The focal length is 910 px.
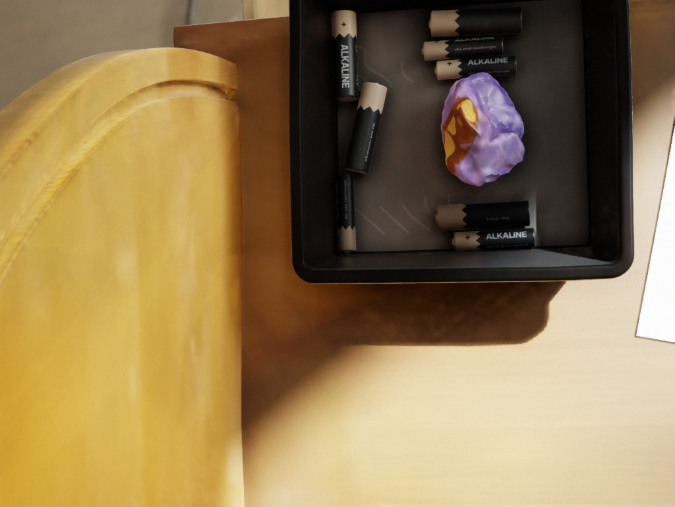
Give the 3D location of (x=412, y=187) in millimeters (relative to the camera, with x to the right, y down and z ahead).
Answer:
(42, -37, 513)

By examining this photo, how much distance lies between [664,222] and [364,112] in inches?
6.81

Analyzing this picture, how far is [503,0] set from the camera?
0.506 metres

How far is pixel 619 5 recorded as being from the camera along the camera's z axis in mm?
451

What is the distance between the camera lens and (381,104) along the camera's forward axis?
50.8cm

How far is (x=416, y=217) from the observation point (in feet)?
1.678

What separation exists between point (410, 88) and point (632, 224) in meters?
0.147

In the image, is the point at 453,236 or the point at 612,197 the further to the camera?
the point at 453,236

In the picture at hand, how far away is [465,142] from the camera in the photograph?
0.474 metres

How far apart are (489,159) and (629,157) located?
0.230 feet

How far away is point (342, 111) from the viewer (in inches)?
20.57

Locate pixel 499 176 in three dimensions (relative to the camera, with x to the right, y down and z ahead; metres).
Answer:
(0.090, -0.042, 0.504)

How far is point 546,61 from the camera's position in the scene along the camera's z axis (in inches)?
19.75

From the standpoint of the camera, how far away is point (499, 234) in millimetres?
493

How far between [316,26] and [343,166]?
0.079m

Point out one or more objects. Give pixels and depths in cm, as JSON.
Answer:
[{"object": "battery", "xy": [486, 218], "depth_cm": 49.1}]

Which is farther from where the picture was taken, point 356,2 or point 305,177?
point 356,2

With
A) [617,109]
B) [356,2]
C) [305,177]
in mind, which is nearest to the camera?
[617,109]
